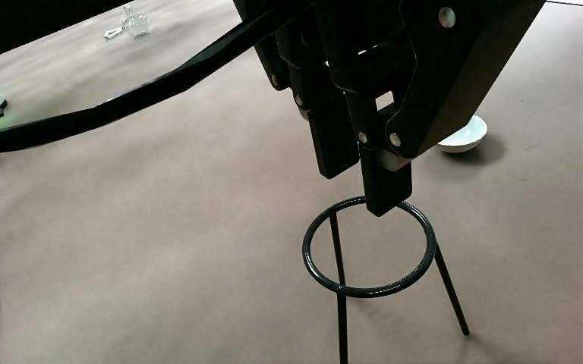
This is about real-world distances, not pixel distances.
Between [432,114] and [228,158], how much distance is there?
0.513 metres

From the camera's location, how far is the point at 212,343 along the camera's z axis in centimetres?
38.0

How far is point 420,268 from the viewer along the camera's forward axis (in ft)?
0.765

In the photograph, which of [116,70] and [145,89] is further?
[116,70]

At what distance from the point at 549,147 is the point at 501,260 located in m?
0.175

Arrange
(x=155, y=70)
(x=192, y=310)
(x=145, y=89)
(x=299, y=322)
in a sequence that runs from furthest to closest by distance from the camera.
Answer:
1. (x=155, y=70)
2. (x=192, y=310)
3. (x=299, y=322)
4. (x=145, y=89)

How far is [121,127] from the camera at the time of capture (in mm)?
790

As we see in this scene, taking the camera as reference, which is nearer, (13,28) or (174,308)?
(174,308)

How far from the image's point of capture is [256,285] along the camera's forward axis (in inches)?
16.47

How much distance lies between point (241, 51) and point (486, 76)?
0.070m

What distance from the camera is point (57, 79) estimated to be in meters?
1.135

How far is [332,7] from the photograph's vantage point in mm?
126

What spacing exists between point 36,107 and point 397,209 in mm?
936

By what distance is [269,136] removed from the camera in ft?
2.075

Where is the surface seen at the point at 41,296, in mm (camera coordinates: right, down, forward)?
(-290, 133, 484)

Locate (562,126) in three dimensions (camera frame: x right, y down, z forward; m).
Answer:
(0.317, -0.065, 0.487)

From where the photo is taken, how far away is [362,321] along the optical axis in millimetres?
360
